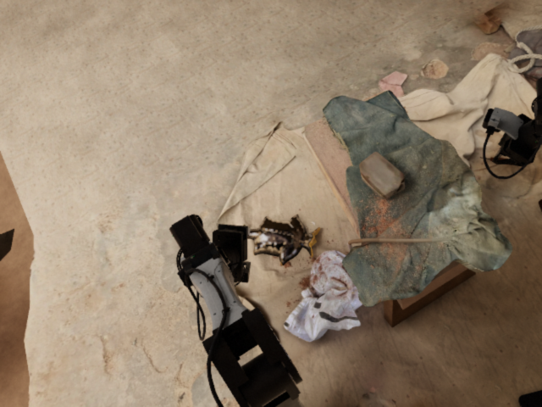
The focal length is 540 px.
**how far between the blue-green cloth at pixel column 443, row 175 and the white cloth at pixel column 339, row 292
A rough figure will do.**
32 centimeters

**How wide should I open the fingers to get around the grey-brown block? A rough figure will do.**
6 centimeters

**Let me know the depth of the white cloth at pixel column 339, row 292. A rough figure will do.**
110 centimeters

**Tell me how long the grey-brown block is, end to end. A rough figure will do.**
9 centimeters

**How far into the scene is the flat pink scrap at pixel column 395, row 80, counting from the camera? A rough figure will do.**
155 centimeters

